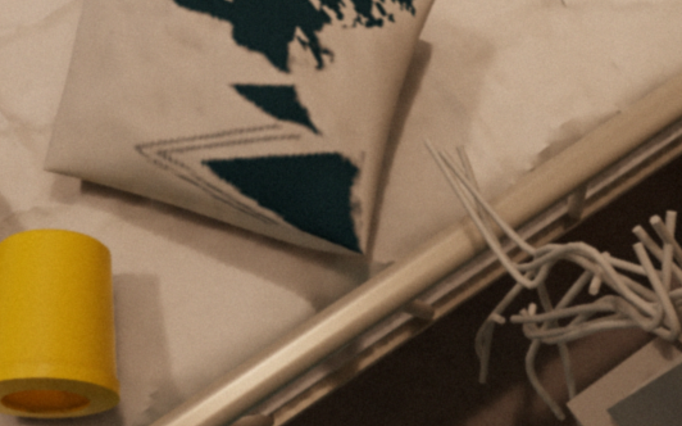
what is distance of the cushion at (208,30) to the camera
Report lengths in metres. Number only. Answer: 0.960
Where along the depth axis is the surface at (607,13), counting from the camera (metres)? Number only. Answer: 1.207
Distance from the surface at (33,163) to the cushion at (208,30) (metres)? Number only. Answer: 0.252
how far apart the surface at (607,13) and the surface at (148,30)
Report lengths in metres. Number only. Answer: 0.534
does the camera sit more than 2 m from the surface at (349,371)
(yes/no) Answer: no
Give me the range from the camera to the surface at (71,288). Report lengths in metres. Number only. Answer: 0.912
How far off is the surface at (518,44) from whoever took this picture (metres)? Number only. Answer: 1.187
